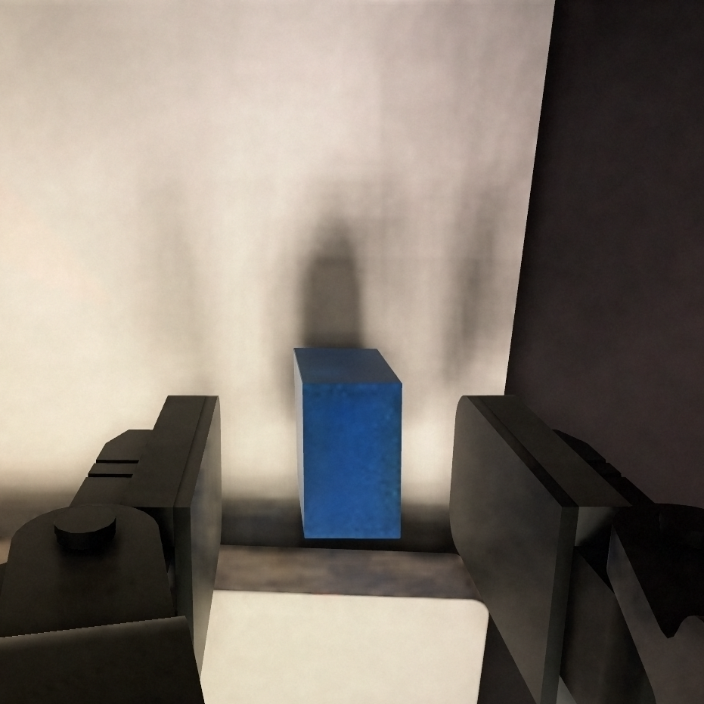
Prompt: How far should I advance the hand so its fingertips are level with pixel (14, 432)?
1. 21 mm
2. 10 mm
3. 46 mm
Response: 1.

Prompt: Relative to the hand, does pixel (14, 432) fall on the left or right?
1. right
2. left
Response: 2.

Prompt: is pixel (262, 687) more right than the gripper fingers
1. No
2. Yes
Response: 1.

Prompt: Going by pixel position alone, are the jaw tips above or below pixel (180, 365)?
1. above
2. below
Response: 2.

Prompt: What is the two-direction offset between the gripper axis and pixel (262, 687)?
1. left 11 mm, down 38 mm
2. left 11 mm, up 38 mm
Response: 1.

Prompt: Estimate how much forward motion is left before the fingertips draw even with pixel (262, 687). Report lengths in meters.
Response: 0.007 m

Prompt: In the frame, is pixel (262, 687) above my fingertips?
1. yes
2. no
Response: 2.

